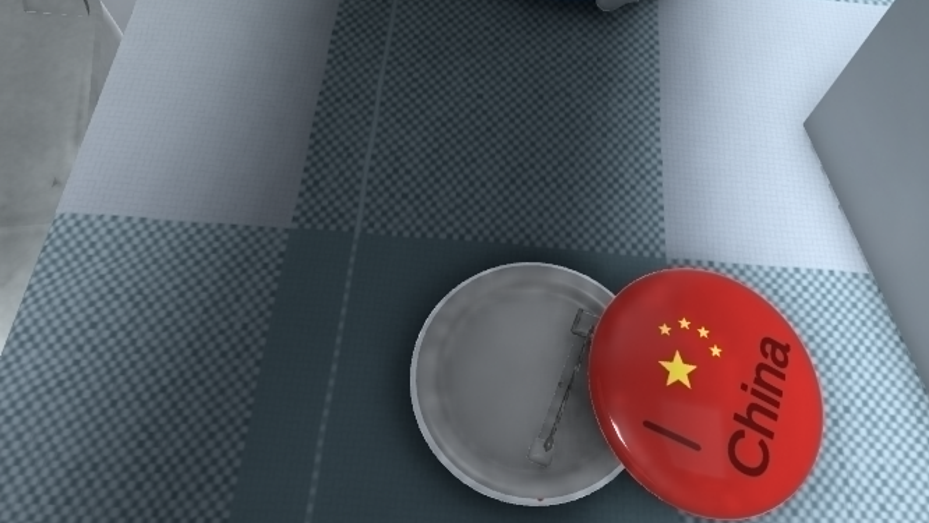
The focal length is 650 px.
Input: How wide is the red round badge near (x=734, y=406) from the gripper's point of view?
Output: Approx. 4.4 centimetres
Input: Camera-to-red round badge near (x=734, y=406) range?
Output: Approx. 10.9 centimetres
